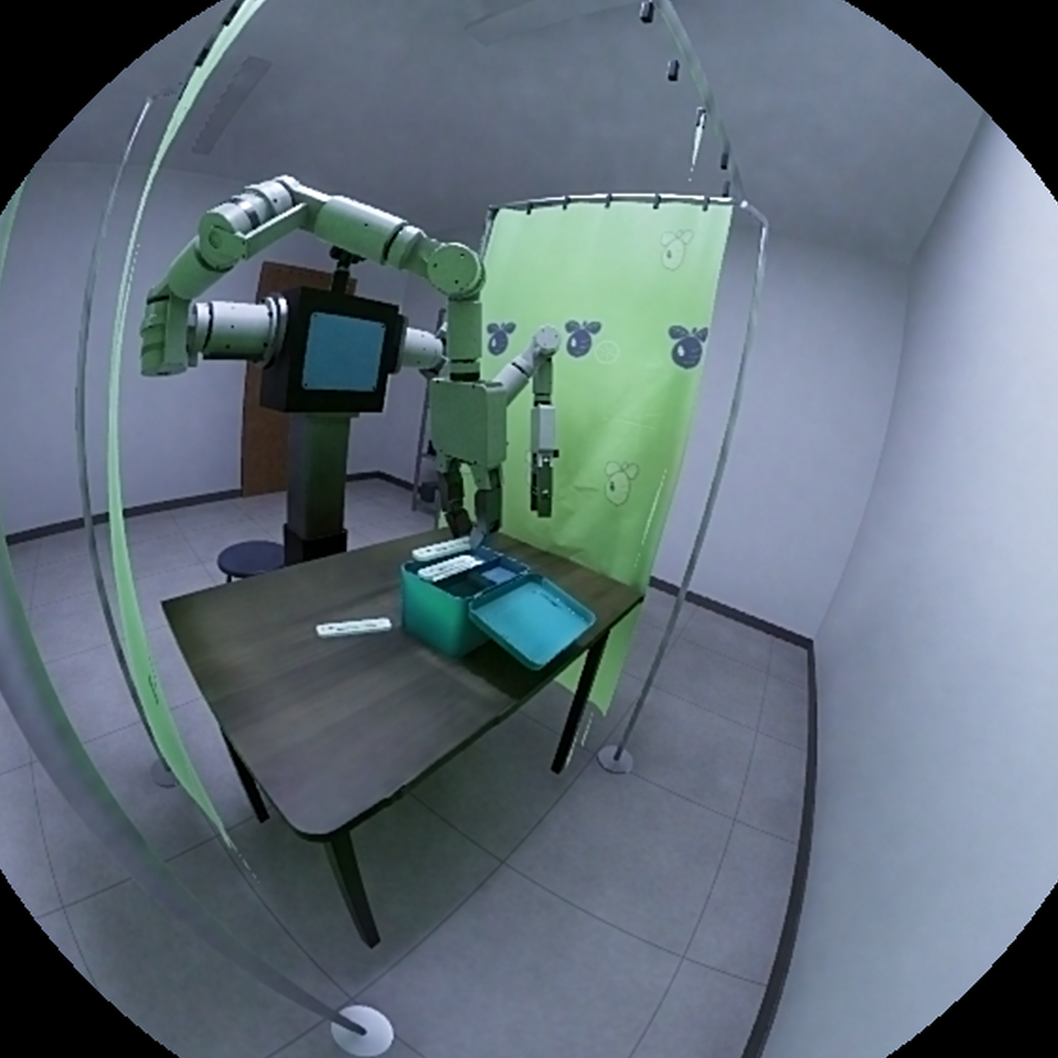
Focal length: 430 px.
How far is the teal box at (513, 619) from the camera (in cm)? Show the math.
True size ≈ 36.2 cm
Edges: (401, 614), (592, 623)
Apparent size = sqrt((592 - 401)^2 + (623 - 614)^2) = 191 px
Distance = focal length * true size / apparent size = 430 * 36.2 / 191 = 81.5 cm
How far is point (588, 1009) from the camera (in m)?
0.58
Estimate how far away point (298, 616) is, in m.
0.74
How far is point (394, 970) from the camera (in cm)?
62.0
